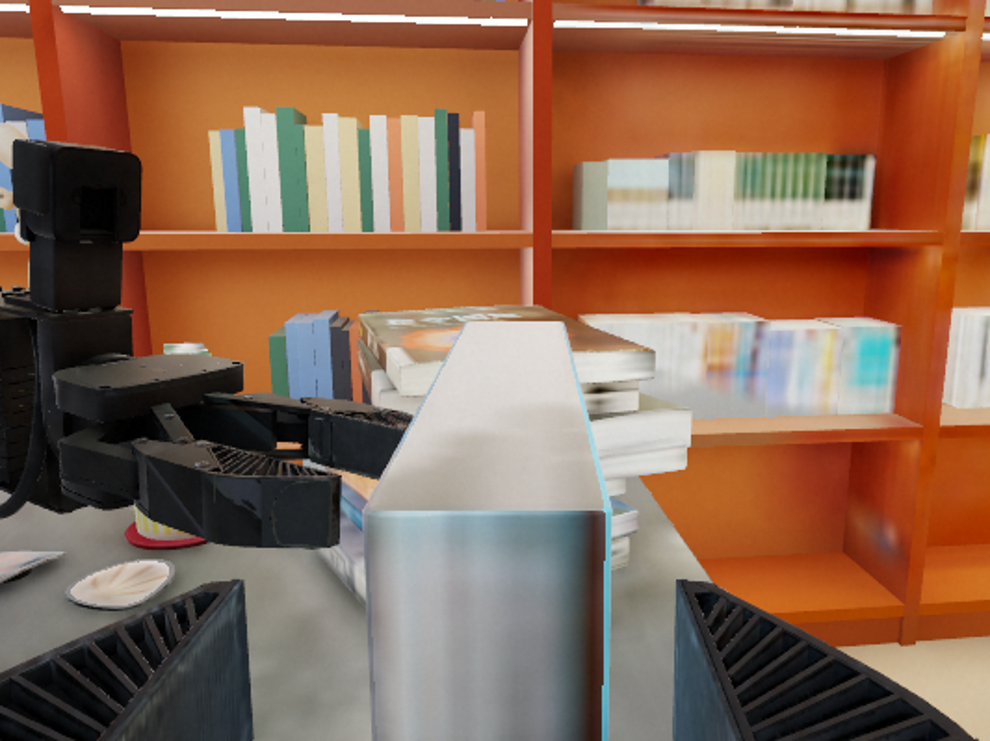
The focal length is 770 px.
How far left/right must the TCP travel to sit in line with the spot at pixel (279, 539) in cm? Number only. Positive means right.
-8.4
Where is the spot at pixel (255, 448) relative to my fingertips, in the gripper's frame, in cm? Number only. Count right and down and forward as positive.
-12.6, 4.3, 23.2
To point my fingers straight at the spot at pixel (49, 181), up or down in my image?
up
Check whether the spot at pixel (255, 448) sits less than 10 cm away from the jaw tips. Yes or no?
No.
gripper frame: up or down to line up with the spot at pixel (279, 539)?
down
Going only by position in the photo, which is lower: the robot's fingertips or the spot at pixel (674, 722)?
The spot at pixel (674, 722).
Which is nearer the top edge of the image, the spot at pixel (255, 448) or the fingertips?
The spot at pixel (255, 448).
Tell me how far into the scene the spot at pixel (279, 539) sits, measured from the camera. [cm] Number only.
26.7
